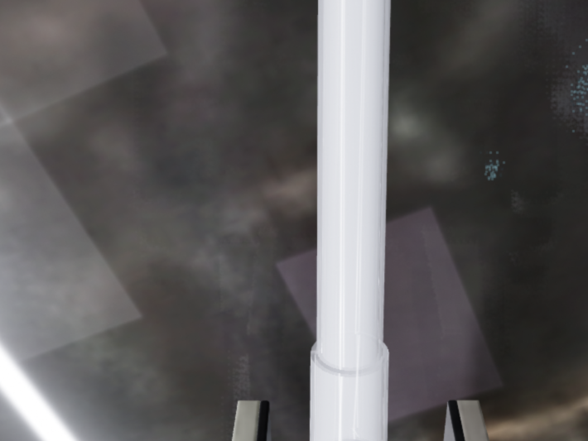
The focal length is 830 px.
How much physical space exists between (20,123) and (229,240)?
3.5cm

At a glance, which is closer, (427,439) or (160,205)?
(160,205)

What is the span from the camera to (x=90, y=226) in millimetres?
130

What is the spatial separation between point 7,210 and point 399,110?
62mm

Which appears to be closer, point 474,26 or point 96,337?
point 474,26

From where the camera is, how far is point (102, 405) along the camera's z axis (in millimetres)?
147

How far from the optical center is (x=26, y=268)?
5.26 inches

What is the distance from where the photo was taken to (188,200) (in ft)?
0.416

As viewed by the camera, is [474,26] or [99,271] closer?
[474,26]

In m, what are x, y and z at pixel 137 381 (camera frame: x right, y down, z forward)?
(-0.027, 0.028, 0.145)

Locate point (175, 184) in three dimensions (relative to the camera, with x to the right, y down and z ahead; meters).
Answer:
(-0.018, -0.005, 0.125)

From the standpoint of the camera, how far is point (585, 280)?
131 mm

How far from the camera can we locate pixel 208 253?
131 mm

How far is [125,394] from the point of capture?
0.146 m

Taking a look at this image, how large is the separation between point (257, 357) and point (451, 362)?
33 mm

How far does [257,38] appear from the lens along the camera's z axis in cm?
11.4

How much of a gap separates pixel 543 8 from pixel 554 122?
0.017m

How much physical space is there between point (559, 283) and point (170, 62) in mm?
70

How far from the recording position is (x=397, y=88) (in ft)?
0.384

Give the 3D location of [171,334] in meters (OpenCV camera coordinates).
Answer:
(-0.021, 0.019, 0.139)
